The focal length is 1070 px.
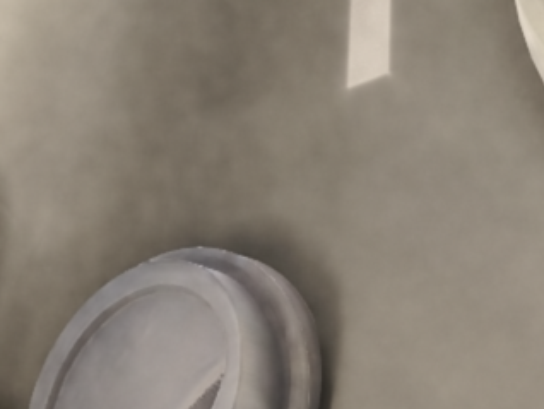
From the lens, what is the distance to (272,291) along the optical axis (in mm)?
265

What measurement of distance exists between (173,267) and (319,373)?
0.05 meters

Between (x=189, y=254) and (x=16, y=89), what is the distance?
156 millimetres

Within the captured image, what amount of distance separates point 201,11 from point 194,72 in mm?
26

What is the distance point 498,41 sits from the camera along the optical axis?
26.8 centimetres

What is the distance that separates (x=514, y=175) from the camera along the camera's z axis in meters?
0.25

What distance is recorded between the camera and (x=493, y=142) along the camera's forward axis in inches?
10.04

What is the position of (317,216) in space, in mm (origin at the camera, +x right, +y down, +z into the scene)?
(12, 3, 281)

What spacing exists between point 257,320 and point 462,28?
0.09 meters

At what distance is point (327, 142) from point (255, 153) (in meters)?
0.03

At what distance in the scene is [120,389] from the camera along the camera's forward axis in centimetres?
27.1

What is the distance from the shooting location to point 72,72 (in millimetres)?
391

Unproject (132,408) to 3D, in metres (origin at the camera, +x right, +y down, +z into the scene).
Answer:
(-0.035, 0.051, 0.265)

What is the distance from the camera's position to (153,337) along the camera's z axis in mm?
272

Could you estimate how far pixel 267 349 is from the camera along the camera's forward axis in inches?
10.03

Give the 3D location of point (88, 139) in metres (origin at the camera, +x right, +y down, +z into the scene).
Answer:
(-0.063, -0.022, 0.365)

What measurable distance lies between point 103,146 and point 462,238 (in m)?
0.15

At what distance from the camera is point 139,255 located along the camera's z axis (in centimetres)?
32.0
